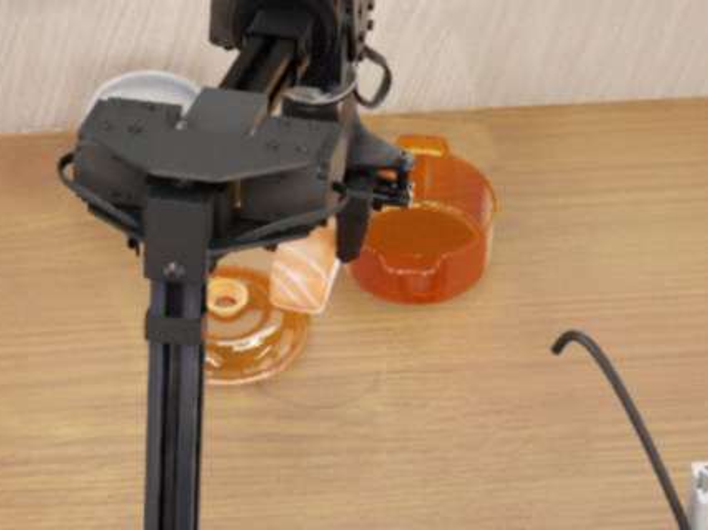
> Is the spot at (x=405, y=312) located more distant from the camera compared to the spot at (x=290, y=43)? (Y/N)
Y.
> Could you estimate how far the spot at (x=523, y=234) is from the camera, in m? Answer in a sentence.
The spot at (x=523, y=234) is at a depth of 1.78 m.
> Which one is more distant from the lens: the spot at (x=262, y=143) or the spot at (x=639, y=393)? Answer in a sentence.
Comparing the spot at (x=639, y=393) and the spot at (x=262, y=143), the more distant object is the spot at (x=639, y=393).
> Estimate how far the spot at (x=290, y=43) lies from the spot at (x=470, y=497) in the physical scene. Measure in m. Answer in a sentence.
As the crow flies, the spot at (x=470, y=497) to the spot at (x=290, y=43) is 0.31 m.
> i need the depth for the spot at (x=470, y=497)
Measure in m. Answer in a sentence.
The spot at (x=470, y=497) is at a depth of 1.65 m.
